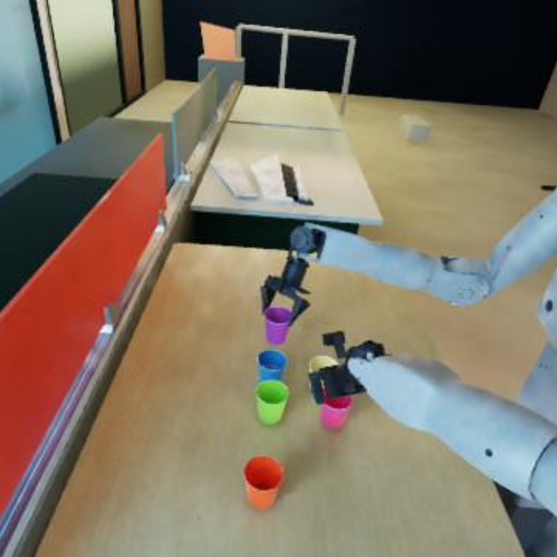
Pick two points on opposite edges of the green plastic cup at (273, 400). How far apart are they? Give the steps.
Physical size ≈ 9.9 cm
Endpoints: (273, 380), (273, 423)
Size in the image = 423 - 380 = 43 px
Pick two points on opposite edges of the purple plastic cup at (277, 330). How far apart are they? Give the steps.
Physical size ≈ 10.4 cm
Endpoints: (277, 306), (277, 345)
Size in the image = 345 - 306 = 39 px
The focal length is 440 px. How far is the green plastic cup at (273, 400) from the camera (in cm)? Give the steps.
Depth = focal length × physical size / size in the image = 440 × 9.9 / 43 = 101.3 cm
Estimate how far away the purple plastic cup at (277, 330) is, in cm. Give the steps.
Depth = focal length × physical size / size in the image = 440 × 10.4 / 39 = 117.3 cm
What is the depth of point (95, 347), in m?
1.144
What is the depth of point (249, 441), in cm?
100.1
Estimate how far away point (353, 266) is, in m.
1.088
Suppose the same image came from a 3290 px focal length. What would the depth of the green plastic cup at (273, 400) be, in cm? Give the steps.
Depth = focal length × physical size / size in the image = 3290 × 9.9 / 43 = 757.5 cm
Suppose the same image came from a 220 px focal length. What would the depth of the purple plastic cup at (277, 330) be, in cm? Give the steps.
Depth = focal length × physical size / size in the image = 220 × 10.4 / 39 = 58.7 cm
